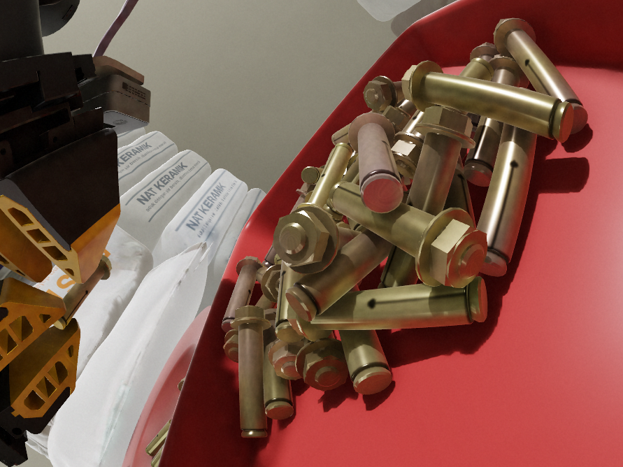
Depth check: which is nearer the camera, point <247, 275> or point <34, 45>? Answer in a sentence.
Point <34, 45> is nearer the lens.
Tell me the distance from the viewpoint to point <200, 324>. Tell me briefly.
Close to 0.247 m.
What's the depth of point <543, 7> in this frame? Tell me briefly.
0.066 m.
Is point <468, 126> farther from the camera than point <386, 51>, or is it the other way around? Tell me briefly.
point <386, 51>
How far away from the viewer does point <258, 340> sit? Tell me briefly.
Close to 0.125 m.
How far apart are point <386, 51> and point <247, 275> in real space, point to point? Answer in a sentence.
It's about 0.200 m.
